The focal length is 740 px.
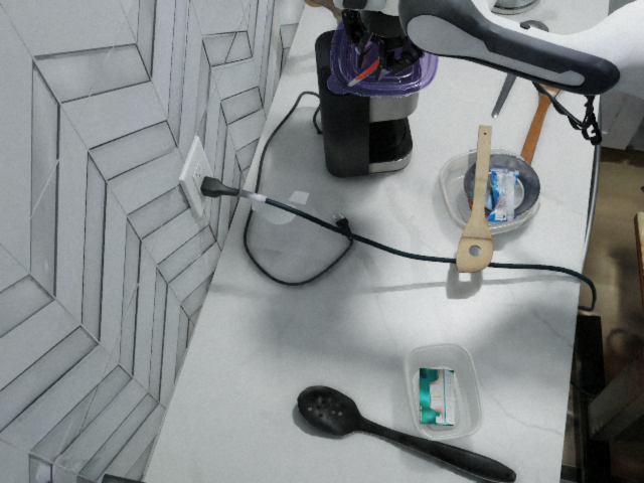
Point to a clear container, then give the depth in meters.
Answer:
(460, 360), 1.197 meters

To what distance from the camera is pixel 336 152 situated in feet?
4.33

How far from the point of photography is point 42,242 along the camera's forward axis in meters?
0.74

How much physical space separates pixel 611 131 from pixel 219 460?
5.402 ft

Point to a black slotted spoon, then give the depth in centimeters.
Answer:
(497,469), 113.3 centimeters

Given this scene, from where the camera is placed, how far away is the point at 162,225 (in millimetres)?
1042

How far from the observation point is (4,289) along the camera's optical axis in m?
0.69

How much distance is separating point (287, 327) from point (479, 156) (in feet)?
1.50

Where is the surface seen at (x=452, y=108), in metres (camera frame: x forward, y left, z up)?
(1.459, -0.259, 0.264)

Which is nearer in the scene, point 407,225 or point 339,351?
point 339,351

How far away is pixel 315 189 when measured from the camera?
4.568 feet

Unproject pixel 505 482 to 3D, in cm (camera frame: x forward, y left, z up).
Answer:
(113.0, -28.2, -37.0)

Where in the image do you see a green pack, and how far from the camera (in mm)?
(435,385), 1195 mm

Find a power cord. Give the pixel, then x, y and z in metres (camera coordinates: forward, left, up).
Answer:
[206,188], at (1.136, 0.178, 0.082)

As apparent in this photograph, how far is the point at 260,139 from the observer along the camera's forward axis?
57.09 inches

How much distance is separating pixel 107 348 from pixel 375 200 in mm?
612

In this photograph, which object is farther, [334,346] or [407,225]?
[407,225]

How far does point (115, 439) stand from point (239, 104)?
596mm

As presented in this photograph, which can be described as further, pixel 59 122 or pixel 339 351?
pixel 339 351

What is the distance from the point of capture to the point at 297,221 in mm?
1364

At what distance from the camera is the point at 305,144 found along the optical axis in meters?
1.44
